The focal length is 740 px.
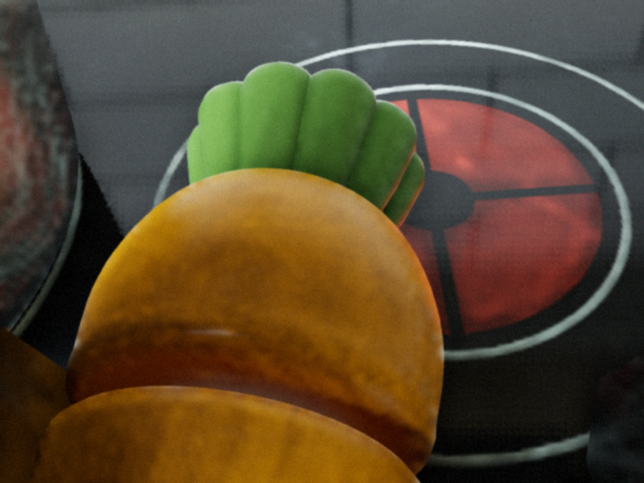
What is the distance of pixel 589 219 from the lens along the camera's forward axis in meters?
0.116

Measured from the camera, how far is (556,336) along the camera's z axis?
0.102m

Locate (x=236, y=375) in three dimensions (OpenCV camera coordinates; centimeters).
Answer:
(-0.7, 1.1, 6.2)

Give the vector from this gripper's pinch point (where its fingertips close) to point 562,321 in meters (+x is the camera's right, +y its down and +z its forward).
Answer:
(0.032, -0.009, 0.020)

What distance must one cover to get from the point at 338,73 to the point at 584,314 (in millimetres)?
49

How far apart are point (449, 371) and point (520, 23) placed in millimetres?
86

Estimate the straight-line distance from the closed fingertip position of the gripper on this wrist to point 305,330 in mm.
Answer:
27

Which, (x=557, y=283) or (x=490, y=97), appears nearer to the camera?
(x=557, y=283)

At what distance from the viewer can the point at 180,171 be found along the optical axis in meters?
0.129

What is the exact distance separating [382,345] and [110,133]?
90 millimetres

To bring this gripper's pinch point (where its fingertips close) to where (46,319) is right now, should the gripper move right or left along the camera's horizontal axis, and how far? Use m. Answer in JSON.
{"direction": "left", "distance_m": 0.042}

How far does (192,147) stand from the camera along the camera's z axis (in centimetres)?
9.5

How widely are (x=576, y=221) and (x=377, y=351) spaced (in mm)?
64

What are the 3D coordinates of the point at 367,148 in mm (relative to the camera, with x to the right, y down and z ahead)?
(5, -11, 86)

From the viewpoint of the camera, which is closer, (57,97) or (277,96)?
(277,96)

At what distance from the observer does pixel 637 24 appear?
0.151 metres

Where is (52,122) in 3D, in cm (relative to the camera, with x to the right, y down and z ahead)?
(-3.8, -1.7, 10.6)

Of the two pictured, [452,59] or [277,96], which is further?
[452,59]

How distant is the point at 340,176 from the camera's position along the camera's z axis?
0.083 m

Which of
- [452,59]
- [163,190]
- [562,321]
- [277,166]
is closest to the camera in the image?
[277,166]

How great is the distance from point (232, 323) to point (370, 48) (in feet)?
0.337

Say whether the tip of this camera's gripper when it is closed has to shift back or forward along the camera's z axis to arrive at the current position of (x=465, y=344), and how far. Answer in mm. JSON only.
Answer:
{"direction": "forward", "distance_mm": 18}

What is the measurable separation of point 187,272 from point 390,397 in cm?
2.0

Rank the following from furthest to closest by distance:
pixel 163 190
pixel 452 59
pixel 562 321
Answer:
pixel 452 59 > pixel 163 190 > pixel 562 321

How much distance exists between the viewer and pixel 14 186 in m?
0.094

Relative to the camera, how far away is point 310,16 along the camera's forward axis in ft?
0.526

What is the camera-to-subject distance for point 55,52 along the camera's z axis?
0.157m
